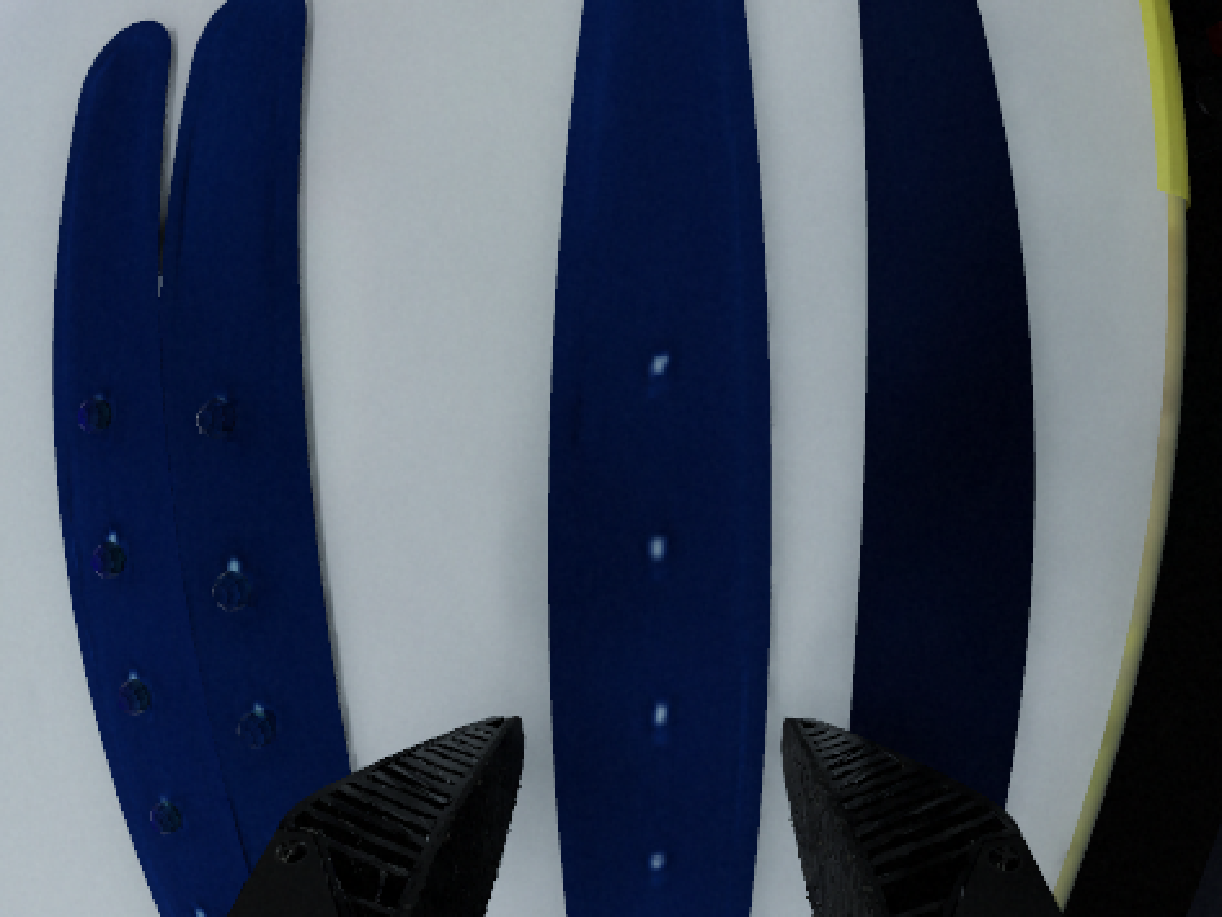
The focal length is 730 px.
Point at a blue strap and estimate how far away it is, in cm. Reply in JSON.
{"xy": [657, 277], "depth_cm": 13.5}
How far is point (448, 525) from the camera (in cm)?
14.8
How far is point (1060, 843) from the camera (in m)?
0.162
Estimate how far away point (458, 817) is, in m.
0.099
